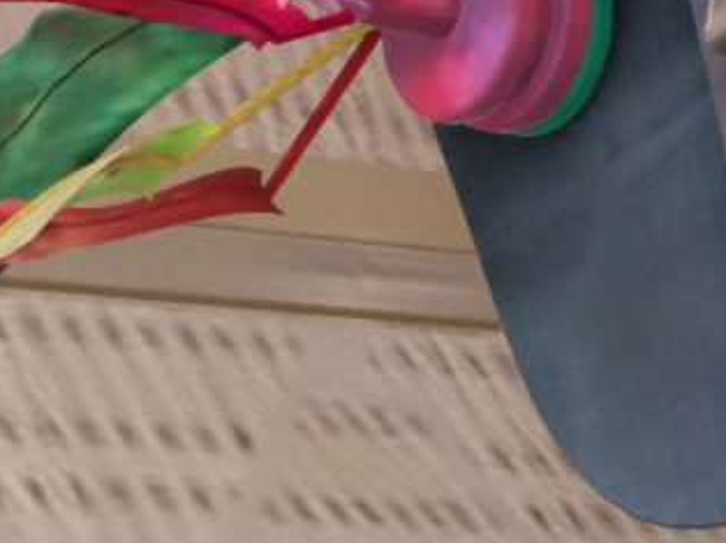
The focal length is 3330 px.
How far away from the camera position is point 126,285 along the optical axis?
34.81 inches

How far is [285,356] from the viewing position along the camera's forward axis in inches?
35.41

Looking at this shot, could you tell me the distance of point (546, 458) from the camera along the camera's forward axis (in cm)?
91.9

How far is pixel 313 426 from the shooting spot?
34.63 inches

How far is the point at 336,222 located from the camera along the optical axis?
95.6 cm

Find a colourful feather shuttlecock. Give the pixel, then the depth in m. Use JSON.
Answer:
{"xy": [475, 19], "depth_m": 0.559}

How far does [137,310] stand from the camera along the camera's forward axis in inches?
34.82

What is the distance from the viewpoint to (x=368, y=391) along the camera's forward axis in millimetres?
905
